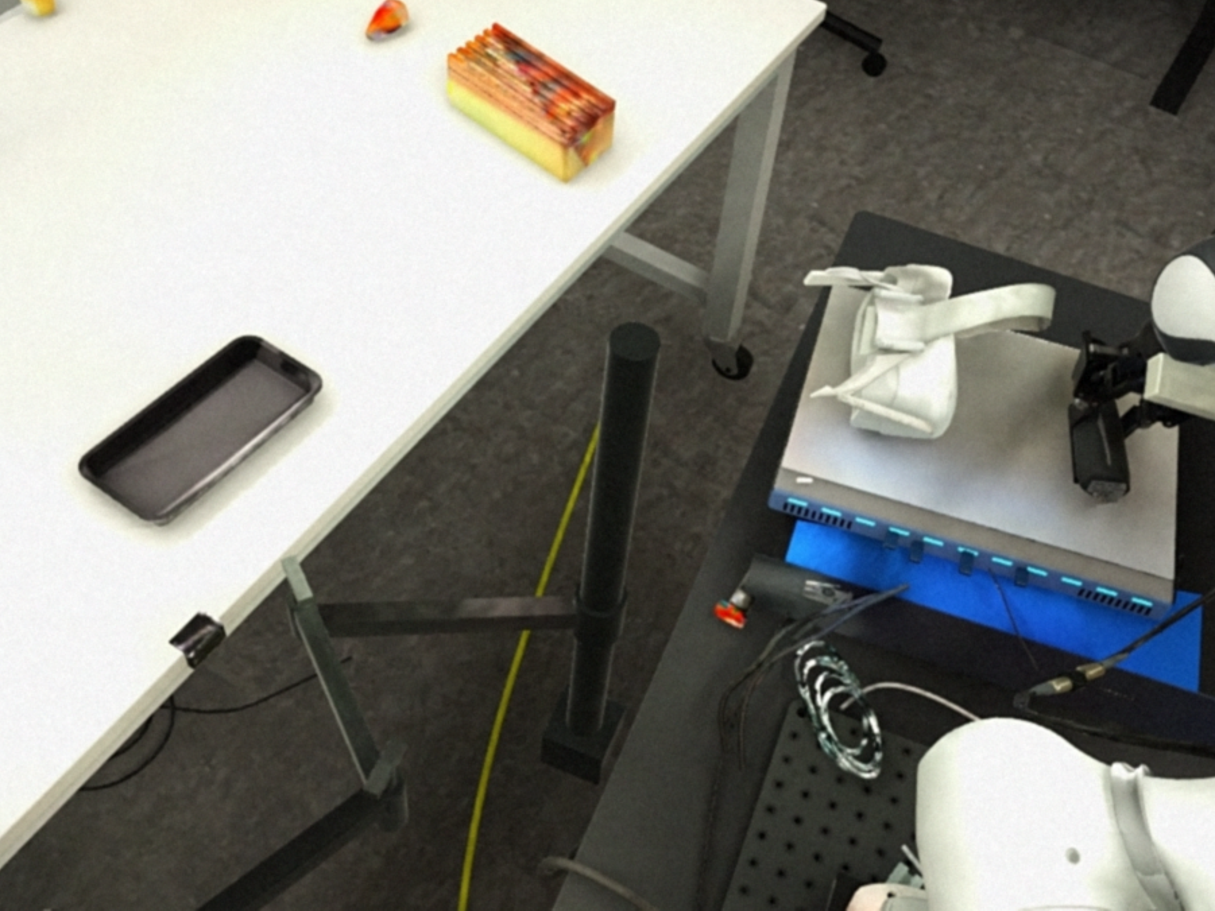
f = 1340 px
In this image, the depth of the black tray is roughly 1.37 metres.
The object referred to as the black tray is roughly 0.23 metres long.
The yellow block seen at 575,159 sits 1.67 metres from the camera.
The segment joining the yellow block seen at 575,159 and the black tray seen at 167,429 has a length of 0.59 metres.
